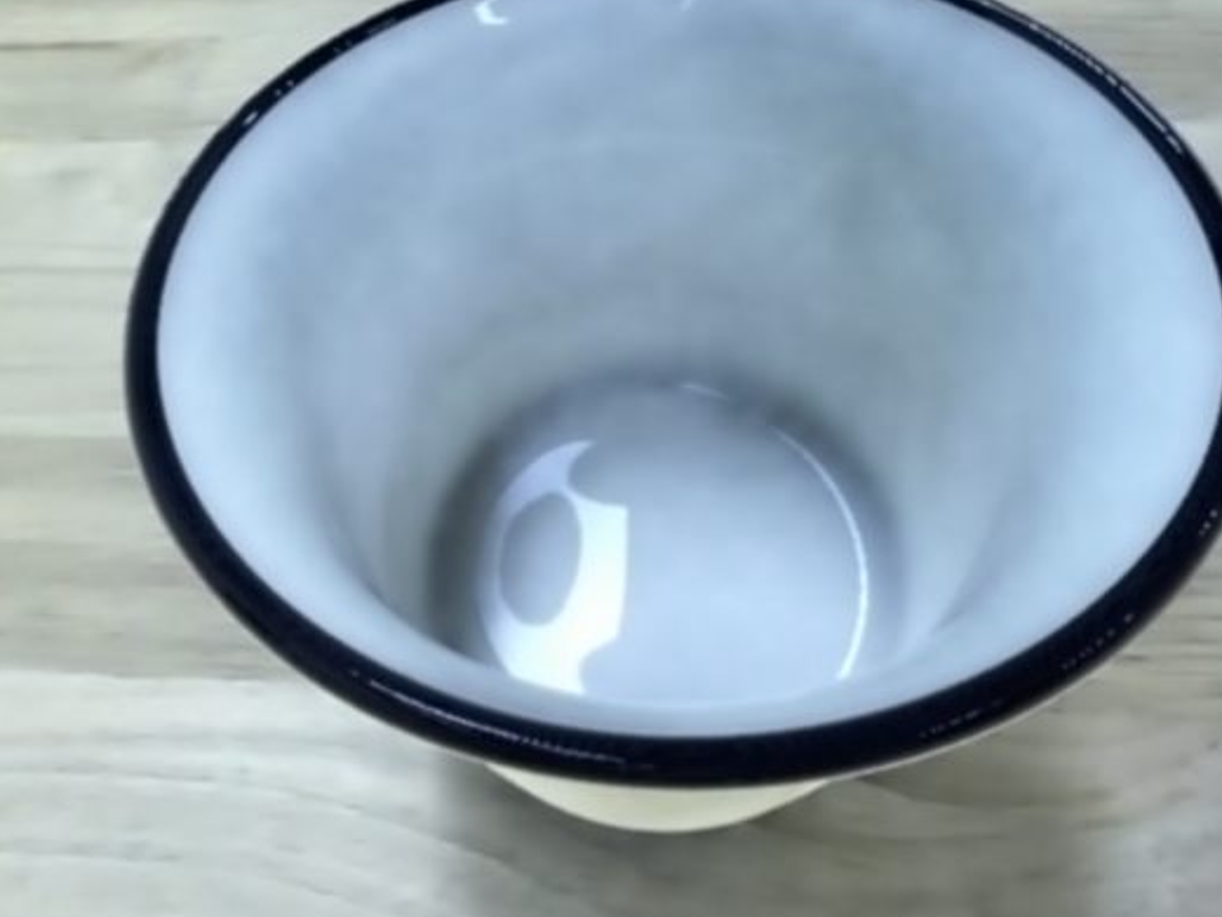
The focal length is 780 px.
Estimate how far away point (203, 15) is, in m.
0.256
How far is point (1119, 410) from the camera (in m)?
0.066
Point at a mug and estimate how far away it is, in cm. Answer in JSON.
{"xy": [710, 419], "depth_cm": 14.9}
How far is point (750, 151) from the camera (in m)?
0.107
